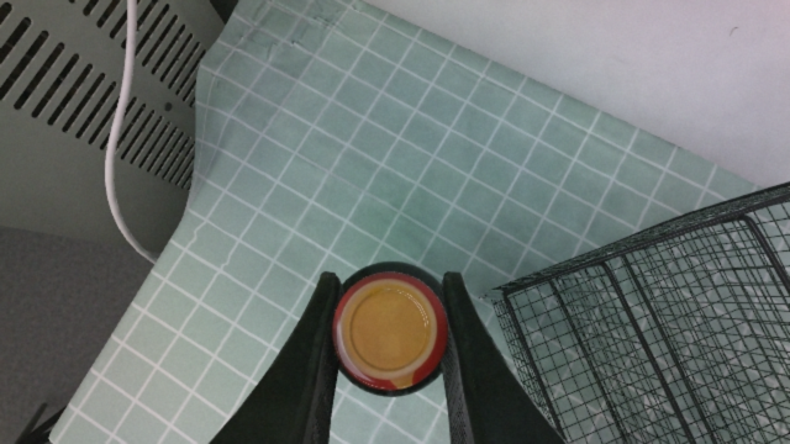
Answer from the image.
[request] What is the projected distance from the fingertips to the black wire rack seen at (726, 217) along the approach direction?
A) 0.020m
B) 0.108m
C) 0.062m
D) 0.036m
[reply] B
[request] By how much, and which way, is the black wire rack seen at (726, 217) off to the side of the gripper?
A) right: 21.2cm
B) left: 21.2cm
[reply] A
